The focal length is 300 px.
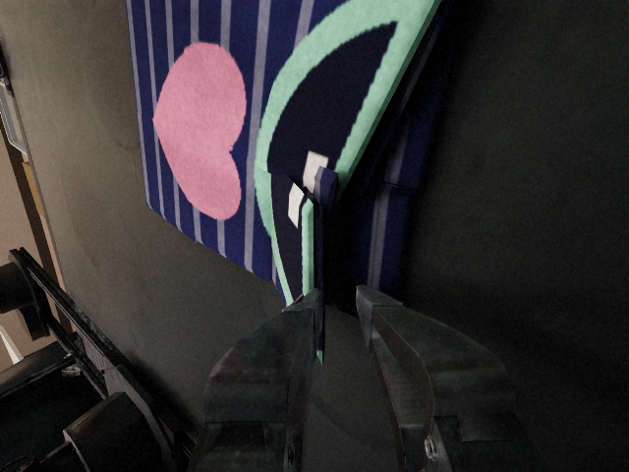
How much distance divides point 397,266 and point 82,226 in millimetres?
480

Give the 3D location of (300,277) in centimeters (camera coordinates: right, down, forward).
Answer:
(-0.7, 2.2, 15.6)

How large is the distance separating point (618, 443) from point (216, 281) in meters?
0.271

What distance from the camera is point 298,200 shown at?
5.53 inches

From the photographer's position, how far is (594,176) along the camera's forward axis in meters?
0.110

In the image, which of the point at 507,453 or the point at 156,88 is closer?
the point at 507,453

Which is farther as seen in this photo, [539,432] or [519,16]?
[539,432]

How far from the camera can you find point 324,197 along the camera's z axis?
5.24 inches

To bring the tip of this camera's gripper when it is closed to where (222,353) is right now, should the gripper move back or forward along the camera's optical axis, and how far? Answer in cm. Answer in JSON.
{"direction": "forward", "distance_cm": 16.7}

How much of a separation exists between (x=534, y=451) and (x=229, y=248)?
7.50 inches

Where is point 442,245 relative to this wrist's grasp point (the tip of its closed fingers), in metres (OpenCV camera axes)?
(0.052, -0.022, 0.003)

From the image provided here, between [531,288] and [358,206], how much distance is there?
0.282 ft

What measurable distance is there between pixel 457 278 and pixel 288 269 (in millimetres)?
88

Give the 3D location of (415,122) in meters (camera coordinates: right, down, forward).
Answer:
(0.043, -0.049, 0.130)

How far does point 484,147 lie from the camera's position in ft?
0.416

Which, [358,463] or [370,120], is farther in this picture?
[358,463]

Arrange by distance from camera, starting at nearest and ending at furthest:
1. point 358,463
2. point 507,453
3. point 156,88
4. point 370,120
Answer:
point 507,453 < point 370,120 < point 156,88 < point 358,463

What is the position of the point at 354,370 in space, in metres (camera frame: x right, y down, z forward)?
(0.028, 0.094, 0.211)

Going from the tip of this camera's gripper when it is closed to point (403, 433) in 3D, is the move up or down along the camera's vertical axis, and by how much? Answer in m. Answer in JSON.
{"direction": "down", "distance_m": 0.035}

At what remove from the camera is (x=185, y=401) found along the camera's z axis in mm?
418

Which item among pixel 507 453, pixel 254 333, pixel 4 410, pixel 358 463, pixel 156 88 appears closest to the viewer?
pixel 507 453

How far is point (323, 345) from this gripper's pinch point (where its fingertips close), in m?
0.036

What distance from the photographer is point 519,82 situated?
0.374 feet

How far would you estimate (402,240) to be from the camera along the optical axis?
14.9 cm

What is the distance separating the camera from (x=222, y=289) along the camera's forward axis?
0.906 ft

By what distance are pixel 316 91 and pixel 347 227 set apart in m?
0.070

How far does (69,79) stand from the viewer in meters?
0.324
